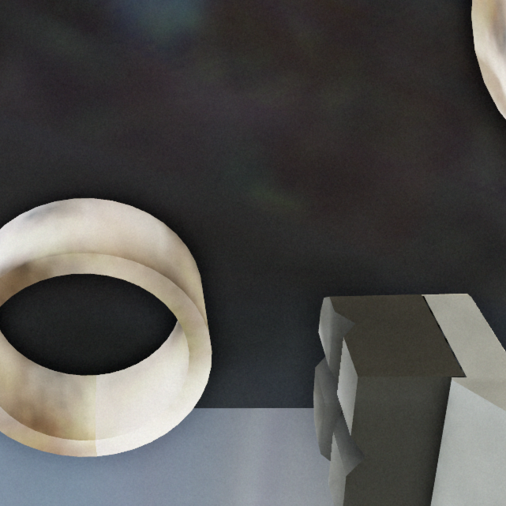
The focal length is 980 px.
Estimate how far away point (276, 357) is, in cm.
12.6
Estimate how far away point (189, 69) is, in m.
0.106
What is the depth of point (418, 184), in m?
0.114
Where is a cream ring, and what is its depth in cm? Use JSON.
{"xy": [40, 238], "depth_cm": 10.7}
